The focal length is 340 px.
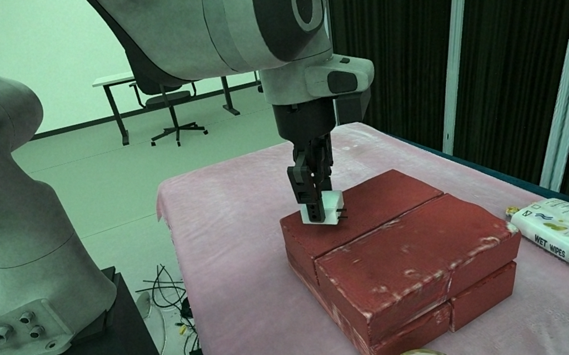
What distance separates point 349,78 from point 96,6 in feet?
0.78

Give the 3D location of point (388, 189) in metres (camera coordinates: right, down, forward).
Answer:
(0.170, 0.021, 0.560)

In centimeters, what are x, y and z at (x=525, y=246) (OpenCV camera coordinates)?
(38.9, 11.2, 55.1)

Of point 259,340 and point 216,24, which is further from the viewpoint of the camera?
point 259,340

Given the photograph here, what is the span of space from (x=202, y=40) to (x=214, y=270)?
1.467 ft

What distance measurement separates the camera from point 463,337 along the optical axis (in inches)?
16.84

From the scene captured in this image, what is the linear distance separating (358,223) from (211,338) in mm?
268

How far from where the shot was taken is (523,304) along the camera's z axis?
45.6cm

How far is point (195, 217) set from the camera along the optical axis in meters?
0.81

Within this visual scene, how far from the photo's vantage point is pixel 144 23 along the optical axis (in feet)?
0.95

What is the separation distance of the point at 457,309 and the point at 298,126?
0.30 metres

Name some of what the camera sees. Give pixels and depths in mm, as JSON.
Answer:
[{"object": "red brick", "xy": [442, 233], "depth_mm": 442}]

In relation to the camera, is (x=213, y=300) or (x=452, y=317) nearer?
(x=452, y=317)

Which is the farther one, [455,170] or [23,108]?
[455,170]

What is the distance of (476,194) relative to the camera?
0.70 metres

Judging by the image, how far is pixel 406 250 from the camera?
42.9cm

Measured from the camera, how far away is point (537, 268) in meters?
0.51

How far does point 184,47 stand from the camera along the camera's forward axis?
291mm
